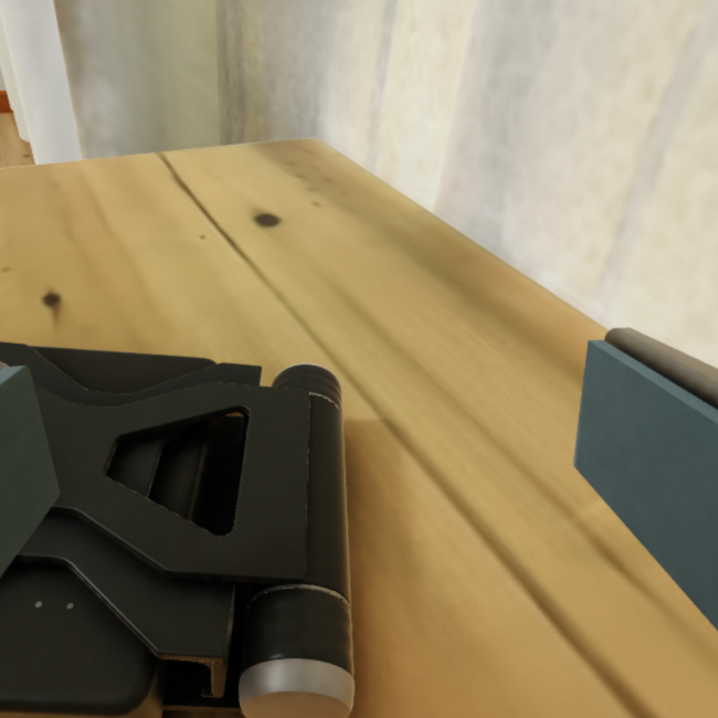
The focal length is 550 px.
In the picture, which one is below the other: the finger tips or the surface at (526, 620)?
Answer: the surface at (526, 620)
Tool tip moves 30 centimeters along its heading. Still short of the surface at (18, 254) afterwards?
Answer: no
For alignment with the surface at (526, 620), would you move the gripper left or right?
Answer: right
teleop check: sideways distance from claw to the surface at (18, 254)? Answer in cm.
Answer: left: 12.9 centimeters
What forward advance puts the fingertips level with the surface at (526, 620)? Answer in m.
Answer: 0.030 meters
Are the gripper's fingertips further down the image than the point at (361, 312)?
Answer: yes
